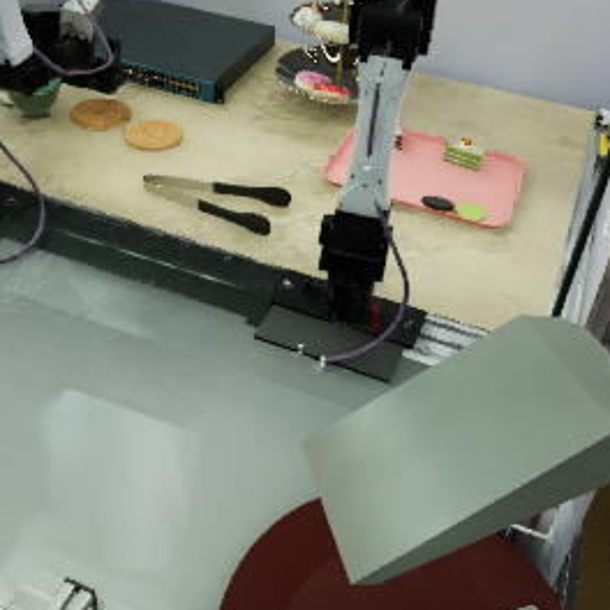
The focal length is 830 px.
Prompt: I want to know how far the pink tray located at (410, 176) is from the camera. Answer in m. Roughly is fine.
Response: Its depth is about 1.4 m.

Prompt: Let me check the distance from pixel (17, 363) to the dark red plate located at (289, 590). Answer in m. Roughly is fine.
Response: 0.4 m

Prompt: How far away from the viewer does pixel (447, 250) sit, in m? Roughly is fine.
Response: Roughly 1.2 m from the viewpoint.

